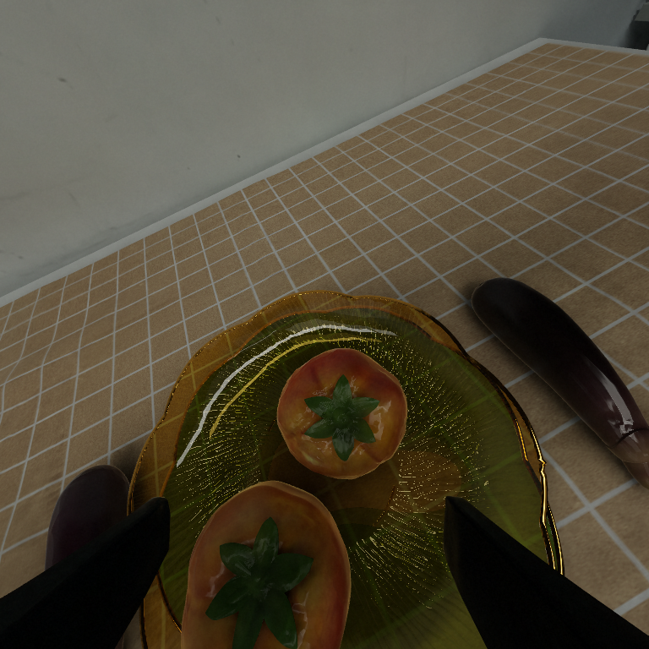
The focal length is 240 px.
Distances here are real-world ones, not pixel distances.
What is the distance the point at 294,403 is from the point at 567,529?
0.185 m

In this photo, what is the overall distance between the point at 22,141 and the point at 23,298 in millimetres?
242

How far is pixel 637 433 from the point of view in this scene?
0.140 m

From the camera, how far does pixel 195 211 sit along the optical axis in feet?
1.396

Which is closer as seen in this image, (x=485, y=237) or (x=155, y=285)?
(x=485, y=237)

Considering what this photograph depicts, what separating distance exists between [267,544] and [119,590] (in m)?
0.058

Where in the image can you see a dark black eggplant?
(559,346)

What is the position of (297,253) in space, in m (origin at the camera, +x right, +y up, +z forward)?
(-0.036, 0.096, 0.317)

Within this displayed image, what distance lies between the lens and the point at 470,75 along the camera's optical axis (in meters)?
0.464

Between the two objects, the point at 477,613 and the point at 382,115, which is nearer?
the point at 477,613

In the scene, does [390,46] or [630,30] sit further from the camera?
[630,30]

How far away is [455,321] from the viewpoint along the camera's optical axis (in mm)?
226

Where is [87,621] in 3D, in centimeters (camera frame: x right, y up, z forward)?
(-5.9, -7.4, 5.9)

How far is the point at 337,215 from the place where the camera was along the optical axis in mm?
338

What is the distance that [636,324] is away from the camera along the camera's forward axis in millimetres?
192

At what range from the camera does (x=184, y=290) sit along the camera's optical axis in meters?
0.325

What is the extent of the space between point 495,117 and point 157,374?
2.009ft

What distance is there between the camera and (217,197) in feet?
1.426
